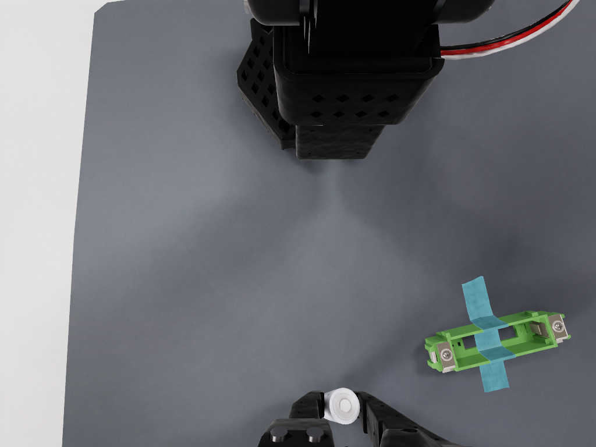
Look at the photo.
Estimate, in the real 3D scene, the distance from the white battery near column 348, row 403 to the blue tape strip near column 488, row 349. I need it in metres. Around 0.108 m
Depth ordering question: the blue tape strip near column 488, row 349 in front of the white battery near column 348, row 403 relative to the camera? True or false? False
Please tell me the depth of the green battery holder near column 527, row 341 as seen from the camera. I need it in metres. Around 0.180 m
